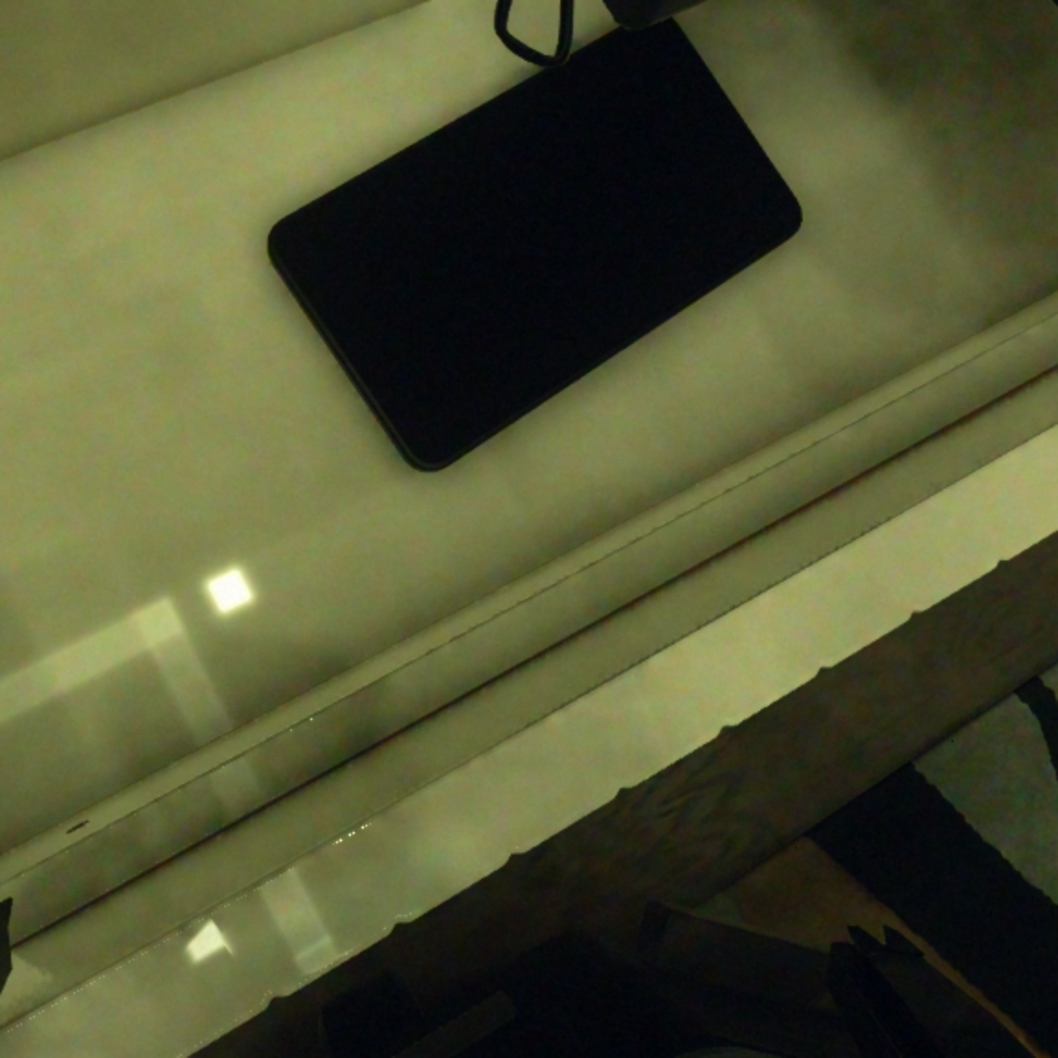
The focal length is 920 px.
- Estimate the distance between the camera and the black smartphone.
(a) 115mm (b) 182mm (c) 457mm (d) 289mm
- (d) 289mm
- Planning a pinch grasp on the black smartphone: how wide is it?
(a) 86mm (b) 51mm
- (a) 86mm
